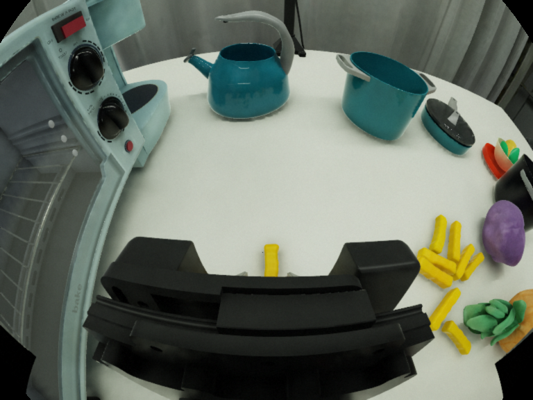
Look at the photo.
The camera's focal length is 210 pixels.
Q: Up-down offset from the TCP line to the teal pot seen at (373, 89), per the wrist camera? Use a full sentence.
A: The end-effector-frame vertical offset from the gripper line to the teal pot comes out to 14.0 centimeters up.
Q: Shift the hand to face the yellow toy fry seen at (438, 230): how much over and up or down? Use a full sentence.
A: The gripper is lined up with the yellow toy fry seen at (438, 230) once it moves 18.2 centimeters right and 1.4 centimeters up.
Q: Relative to the claw's center line in the wrist camera, how far up or down is the purple plush vegetable? Use a full sentence.
A: For the arm to point straight at the purple plush vegetable, its up/down shift in the gripper's own frame is 4.2 centimeters up.
Q: Where does the purple plush vegetable sit laterally compared with the fingertips? Use a full sentence.
A: To line the gripper up with the purple plush vegetable, it needs to move 28.2 centimeters right.
Q: does the point at (366, 150) fall within 10 centimeters of gripper tips
Return a boolean.
A: False
Q: How far are the tips of the gripper jaws from the point at (486, 167)? Use a full sentence.
A: The separation between the fingertips and the point at (486, 167) measures 43.5 centimeters.
